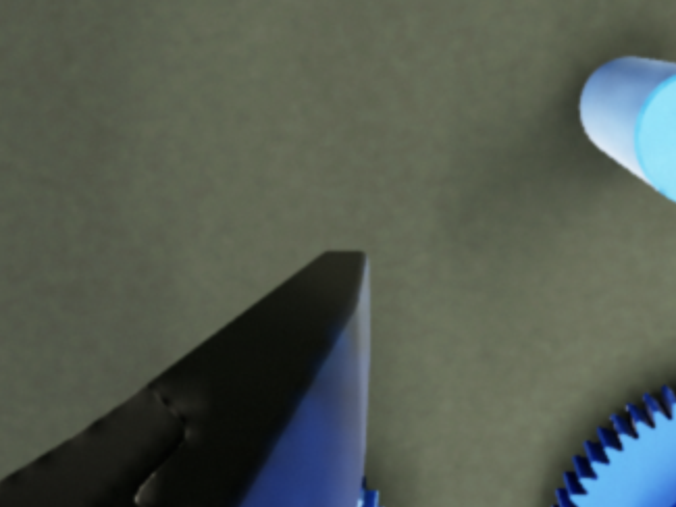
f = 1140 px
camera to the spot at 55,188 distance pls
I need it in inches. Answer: 7.4 in
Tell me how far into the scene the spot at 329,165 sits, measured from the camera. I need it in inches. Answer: 7.2 in
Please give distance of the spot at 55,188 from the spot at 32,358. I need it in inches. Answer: 1.2 in
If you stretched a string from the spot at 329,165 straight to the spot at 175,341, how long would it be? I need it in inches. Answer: 1.6 in
